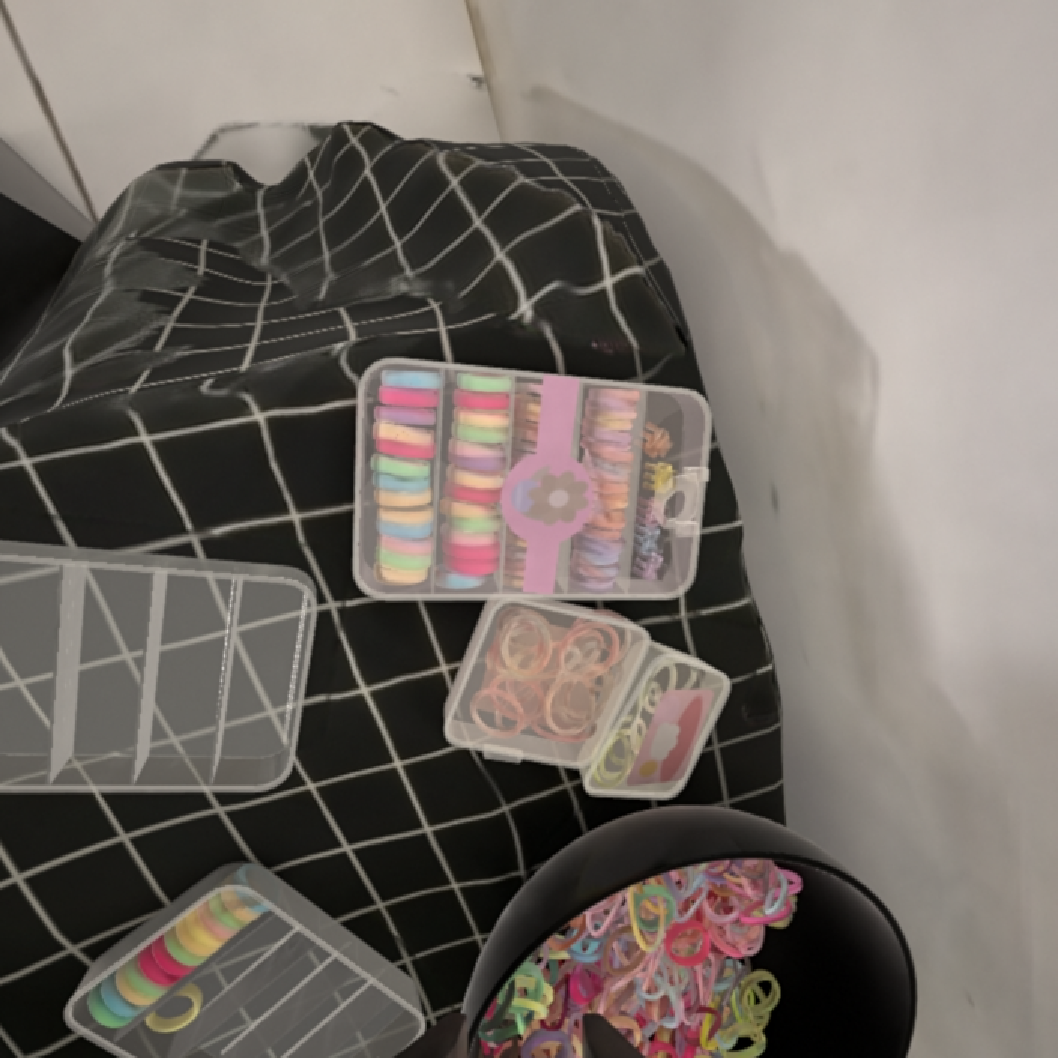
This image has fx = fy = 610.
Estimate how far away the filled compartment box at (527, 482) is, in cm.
21.1
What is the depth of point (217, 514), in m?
0.20
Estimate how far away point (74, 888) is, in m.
0.22
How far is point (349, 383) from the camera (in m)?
0.20
